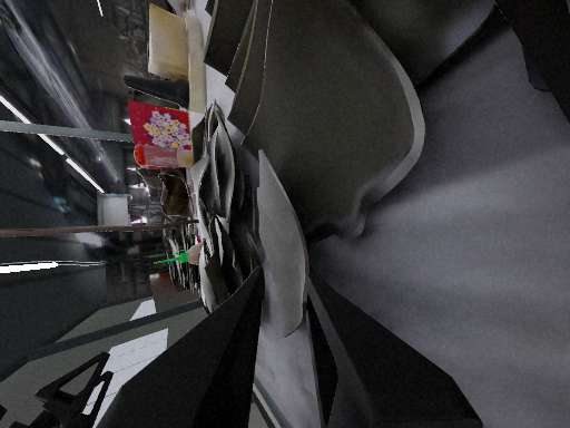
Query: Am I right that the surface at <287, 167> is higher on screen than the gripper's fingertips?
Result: yes
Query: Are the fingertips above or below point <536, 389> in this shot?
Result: above
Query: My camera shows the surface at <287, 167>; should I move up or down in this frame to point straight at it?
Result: up
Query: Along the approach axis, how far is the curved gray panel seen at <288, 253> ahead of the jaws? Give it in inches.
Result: 0.9
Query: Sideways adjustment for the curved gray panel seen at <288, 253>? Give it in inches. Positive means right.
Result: 0.2
